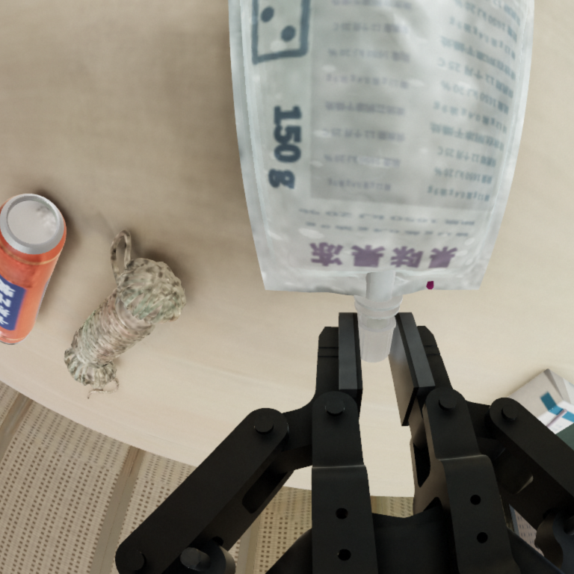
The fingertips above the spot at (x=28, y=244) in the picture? No
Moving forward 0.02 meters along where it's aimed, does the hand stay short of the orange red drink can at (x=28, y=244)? Yes
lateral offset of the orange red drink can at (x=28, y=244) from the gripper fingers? Left 186 millimeters
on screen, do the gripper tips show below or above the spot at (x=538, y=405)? Above
